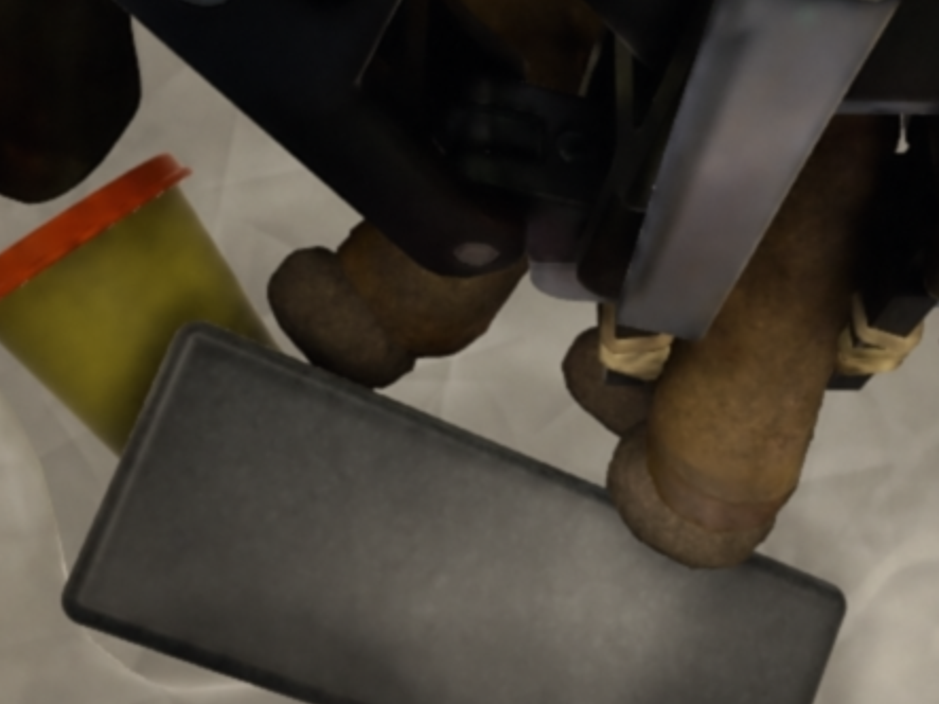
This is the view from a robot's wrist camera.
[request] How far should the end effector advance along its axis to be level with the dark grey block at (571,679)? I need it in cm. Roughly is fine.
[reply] 2
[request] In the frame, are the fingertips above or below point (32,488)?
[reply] above
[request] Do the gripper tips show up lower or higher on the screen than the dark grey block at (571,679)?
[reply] higher
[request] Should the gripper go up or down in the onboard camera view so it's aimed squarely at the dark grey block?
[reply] down
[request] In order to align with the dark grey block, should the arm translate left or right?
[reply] left
